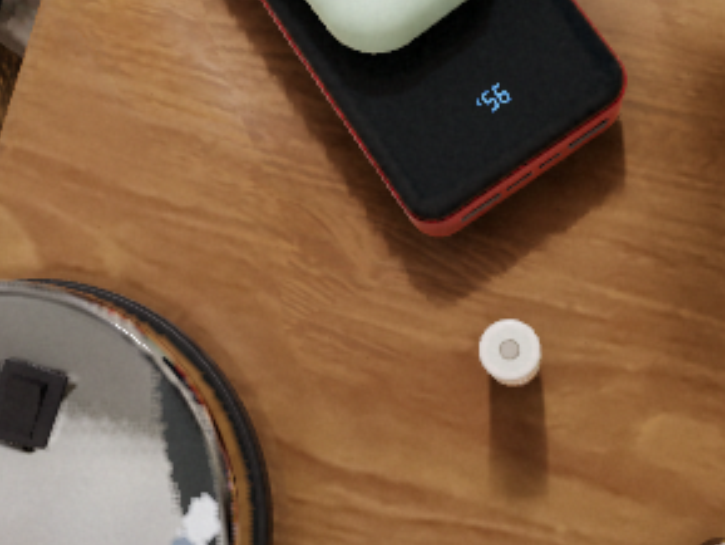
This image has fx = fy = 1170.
the spot at (518, 538) depth (centimetres) = 31.5
the spot at (6, 506) to the spot at (563, 146) straight line (centimetres) = 17.2
the spot at (520, 345) camera range (centimetres) = 27.2
the spot at (209, 485) camera depth (centimetres) = 29.7
camera range to the spot at (6, 506) (centimetres) = 30.4
the spot at (184, 543) observed depth (centimetres) = 29.6
the spot at (520, 345) / the spot at (518, 538) distance (centimetres) = 6.9
Euclidean the spot at (337, 177)–the spot at (209, 485) (centimetres) = 9.5
